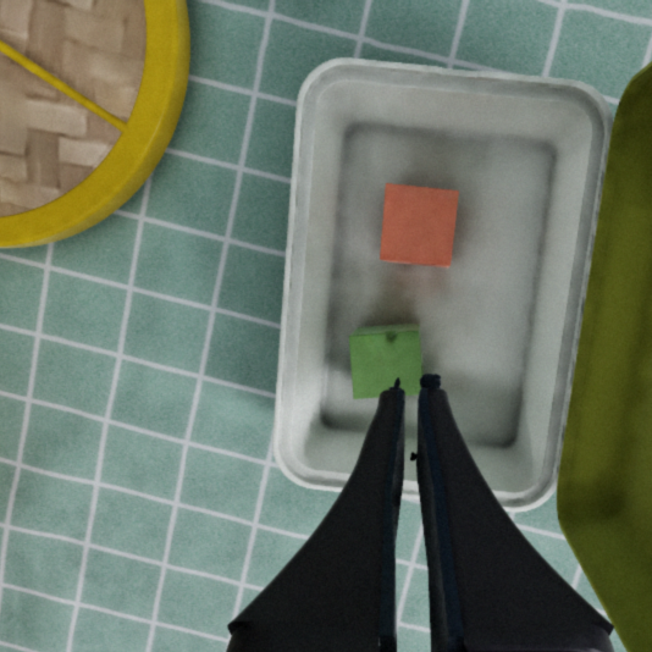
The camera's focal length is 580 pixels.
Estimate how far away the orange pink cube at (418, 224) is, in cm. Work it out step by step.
Actual size ≈ 3.6 cm
Edge pixels: (414, 264), (422, 186)
Apparent size = sqrt((422 - 414)^2 + (264 - 186)^2) = 78 px
Depth = focal length * actual size / apparent size = 580 * 3.6 / 78 = 26.8 cm
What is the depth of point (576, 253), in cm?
25.3
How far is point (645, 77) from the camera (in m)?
0.211
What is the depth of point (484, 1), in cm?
29.0
